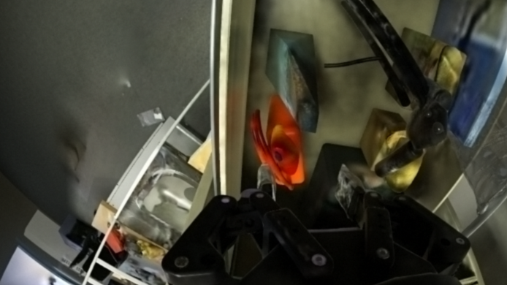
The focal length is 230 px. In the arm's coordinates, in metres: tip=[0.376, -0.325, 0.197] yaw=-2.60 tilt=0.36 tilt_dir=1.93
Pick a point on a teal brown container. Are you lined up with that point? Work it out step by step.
Teal brown container: pixel (292, 52)
Going straight down, the gripper lands at: (293, 80)
Error right in the image ~ -0.011 m
Error up in the image ~ 0.074 m
Image right, in the arm's axes = (cos(yaw), sin(yaw)) = (cos(-2.60), sin(-2.60)) = (-0.857, -0.516)
Image up, in the arm's axes = (-sin(yaw), cos(yaw)) = (0.516, -0.857)
Move = error right * image right + error up * image up = -0.011 * (-0.857, -0.516) + 0.074 * (0.516, -0.857) = (0.048, -0.058) m
Target = tip + move = (0.376, -0.325) + (0.048, -0.058) = (0.424, -0.383) m
Distance to move = sqrt(0.048**2 + (-0.058)**2) = 0.075 m
Lined up (within 0.02 m)? 0.075 >= 0.02, so no
